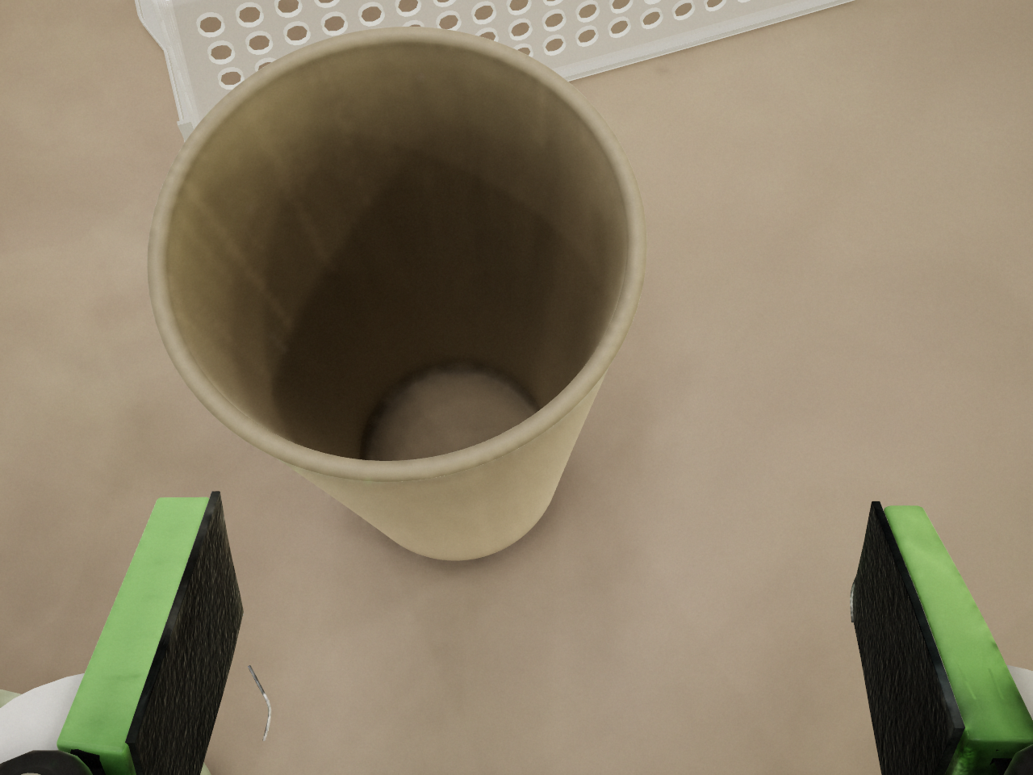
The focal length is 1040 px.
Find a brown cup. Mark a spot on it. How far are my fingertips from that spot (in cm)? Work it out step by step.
Where the fingertips would meet: pixel (540, 491), depth ~ 15.2 cm
Brown cup: pixel (346, 211), depth ~ 24.1 cm
Forward = object depth - fingertip depth = 24.1 - 15.2 = 8.9 cm
Right of the fingertips ~ -4.3 cm
Down from the fingertips ~ -5.6 cm
Distance = sqrt(forward**2 + right**2 + down**2) = sqrt(8.9**2 + (-4.3)**2 + (-5.6)**2) = 11.4 cm
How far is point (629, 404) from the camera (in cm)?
33.8
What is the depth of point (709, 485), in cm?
33.0
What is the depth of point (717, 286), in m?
0.351
